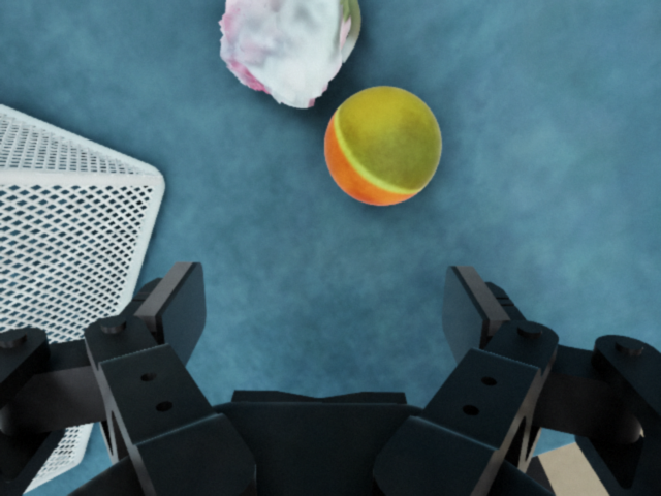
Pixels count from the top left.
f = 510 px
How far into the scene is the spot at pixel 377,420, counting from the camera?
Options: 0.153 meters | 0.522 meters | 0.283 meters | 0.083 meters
0.083 meters
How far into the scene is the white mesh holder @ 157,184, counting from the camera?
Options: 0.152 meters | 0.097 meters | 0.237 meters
0.237 meters
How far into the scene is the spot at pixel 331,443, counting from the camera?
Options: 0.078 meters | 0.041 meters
0.078 meters
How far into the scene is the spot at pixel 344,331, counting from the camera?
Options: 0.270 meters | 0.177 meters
0.270 meters
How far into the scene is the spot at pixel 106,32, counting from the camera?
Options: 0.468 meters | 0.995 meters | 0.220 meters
0.220 meters
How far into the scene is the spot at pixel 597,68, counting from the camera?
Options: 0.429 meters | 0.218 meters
0.218 meters
